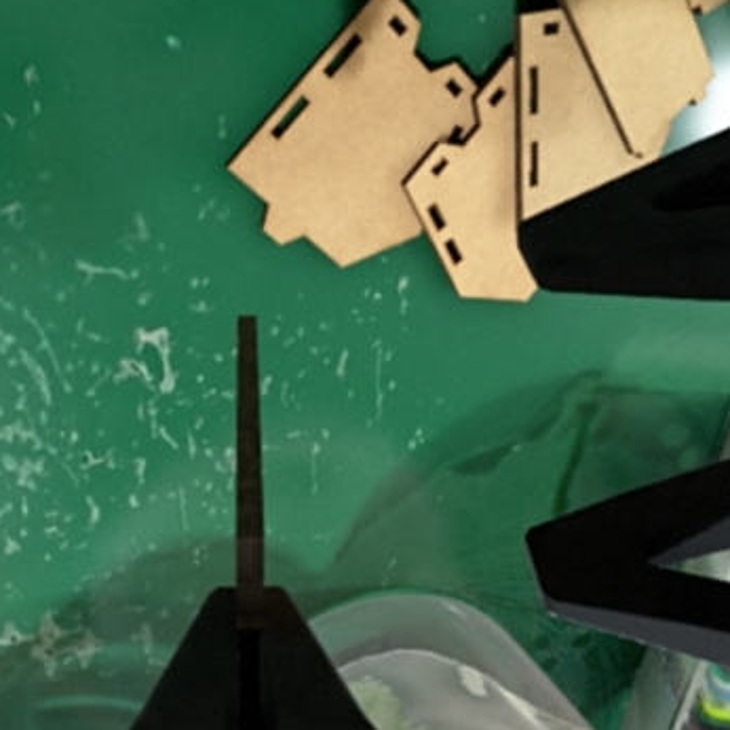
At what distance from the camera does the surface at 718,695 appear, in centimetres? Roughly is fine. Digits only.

32

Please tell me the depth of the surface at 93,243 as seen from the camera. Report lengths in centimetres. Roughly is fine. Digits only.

21

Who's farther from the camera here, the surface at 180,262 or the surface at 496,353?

surface at 496,353

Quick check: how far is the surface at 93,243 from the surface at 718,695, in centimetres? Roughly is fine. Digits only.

24

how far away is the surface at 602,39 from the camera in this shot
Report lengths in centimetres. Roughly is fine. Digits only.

24

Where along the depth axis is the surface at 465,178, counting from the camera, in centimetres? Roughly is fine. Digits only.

24

